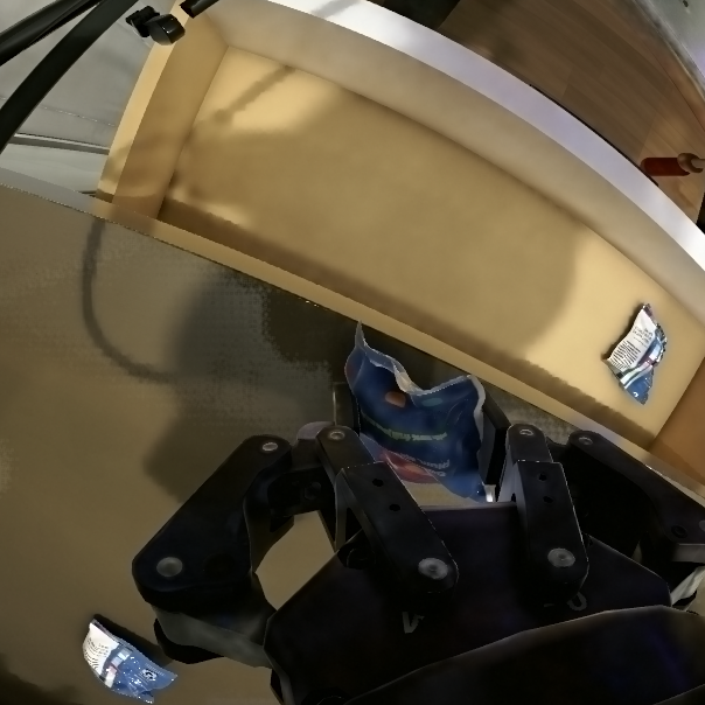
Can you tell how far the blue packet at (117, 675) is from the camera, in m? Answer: Seen from the camera, the blue packet at (117, 675) lies at a depth of 0.236m.
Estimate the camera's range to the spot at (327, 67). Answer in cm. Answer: The range from the camera to the spot at (327, 67) is 25.3cm.
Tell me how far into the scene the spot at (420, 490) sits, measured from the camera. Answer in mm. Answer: In camera coordinates, the spot at (420, 490) has a depth of 208mm.
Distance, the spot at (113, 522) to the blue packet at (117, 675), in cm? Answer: A string stretched from the spot at (113, 522) to the blue packet at (117, 675) would measure 15.3cm.
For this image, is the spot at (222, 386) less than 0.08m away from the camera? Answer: no
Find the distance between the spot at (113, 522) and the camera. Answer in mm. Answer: The depth of the spot at (113, 522) is 205mm.
